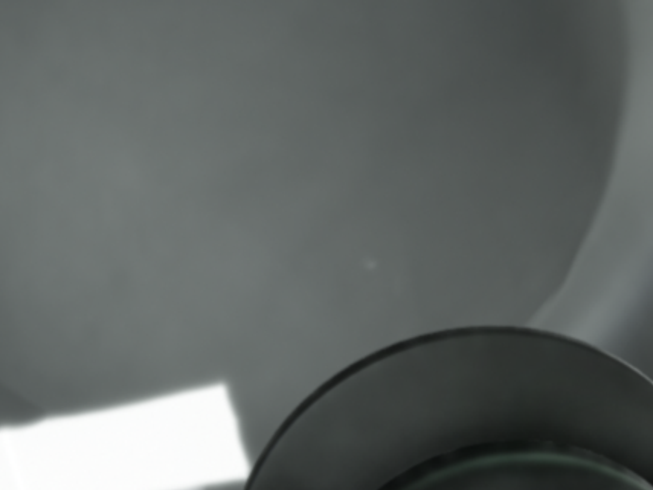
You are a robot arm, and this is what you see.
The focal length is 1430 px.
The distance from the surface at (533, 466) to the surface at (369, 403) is 2.3 centimeters.
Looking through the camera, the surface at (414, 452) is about 16.2 centimeters away.
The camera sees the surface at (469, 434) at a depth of 16.2 centimeters.
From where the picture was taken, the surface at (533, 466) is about 14.7 centimeters away.
